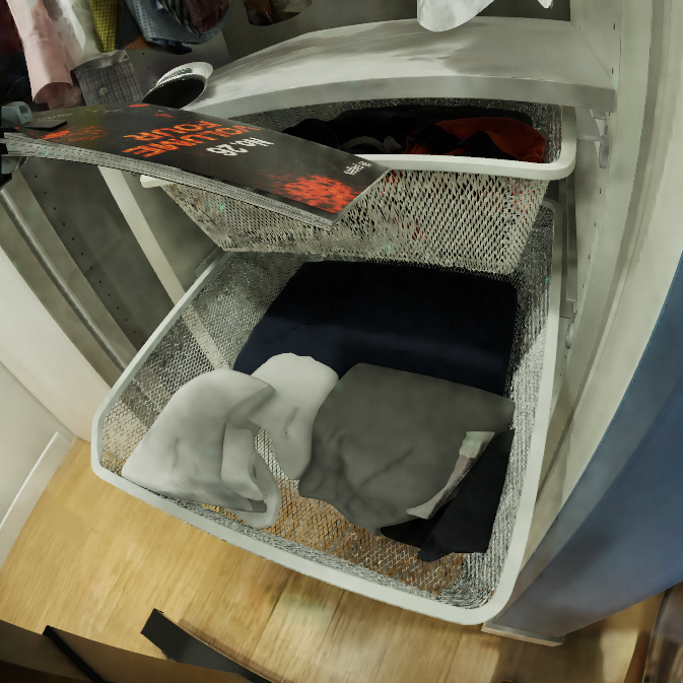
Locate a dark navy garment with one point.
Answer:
(468, 346)

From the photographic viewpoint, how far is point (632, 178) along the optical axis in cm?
23.2

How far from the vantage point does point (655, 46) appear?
0.165 m

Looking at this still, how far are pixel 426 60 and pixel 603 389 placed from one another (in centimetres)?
28.8

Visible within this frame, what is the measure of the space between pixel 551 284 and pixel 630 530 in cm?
26.3

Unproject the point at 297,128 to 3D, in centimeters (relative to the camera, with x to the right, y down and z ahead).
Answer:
(-5.7, -27.5, 51.2)

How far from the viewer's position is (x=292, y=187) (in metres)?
0.179

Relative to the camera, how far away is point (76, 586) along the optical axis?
909mm

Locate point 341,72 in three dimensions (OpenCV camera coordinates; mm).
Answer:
(-2, -215, 300)

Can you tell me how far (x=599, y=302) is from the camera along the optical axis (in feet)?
1.035

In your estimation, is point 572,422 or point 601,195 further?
point 572,422

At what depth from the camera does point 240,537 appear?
1.047 ft

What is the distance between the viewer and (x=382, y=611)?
765mm

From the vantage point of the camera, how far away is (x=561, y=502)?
13.55 inches

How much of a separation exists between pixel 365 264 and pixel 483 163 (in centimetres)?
38.3

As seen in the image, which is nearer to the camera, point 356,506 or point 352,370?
point 356,506

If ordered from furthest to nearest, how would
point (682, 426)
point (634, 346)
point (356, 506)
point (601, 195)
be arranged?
point (356, 506) → point (601, 195) → point (634, 346) → point (682, 426)

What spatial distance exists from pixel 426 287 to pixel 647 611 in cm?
81.1
